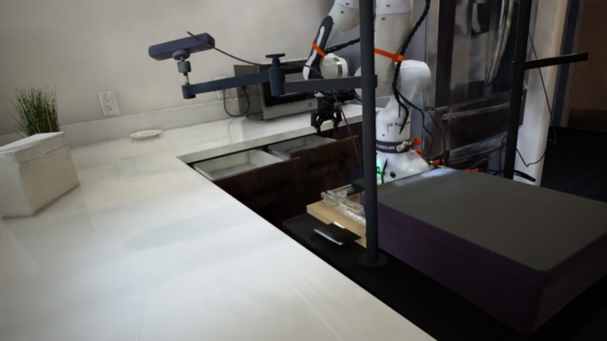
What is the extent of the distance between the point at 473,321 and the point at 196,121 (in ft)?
5.76

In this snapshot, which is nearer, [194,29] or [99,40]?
[99,40]

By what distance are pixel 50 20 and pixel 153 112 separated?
22.90 inches

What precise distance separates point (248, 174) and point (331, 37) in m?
0.57

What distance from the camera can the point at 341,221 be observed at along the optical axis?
3.641ft

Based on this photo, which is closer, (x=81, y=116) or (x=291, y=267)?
(x=291, y=267)

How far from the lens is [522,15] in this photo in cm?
102.5

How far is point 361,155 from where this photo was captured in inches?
80.91

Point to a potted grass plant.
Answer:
(44, 124)

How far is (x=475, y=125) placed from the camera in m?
2.04

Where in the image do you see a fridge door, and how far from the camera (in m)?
(470, 42), 1.845 m

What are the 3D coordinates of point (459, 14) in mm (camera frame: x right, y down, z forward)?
(744, -747, 1751)

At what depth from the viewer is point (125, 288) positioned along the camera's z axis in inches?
25.69

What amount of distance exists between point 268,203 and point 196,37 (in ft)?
2.44

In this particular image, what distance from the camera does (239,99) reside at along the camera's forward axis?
213.9cm

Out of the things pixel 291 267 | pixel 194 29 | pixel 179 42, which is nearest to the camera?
pixel 291 267

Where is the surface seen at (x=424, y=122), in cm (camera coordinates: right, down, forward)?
(63.0, -25.1, 190.2)

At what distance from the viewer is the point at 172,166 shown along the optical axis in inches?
52.77

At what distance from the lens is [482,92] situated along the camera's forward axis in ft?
6.58
